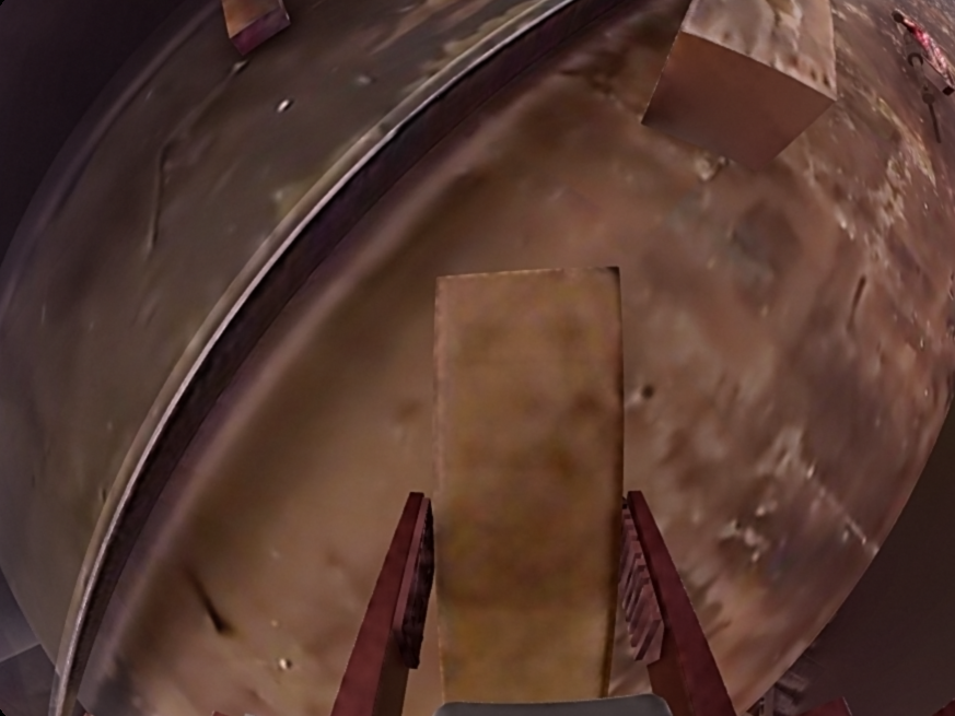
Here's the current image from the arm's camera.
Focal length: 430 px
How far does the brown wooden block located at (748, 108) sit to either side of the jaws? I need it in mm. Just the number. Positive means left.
-99

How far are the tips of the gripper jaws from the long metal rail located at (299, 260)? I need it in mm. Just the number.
140

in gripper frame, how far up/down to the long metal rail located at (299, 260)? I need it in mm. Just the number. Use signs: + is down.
-63

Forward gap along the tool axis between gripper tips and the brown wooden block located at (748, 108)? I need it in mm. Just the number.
88

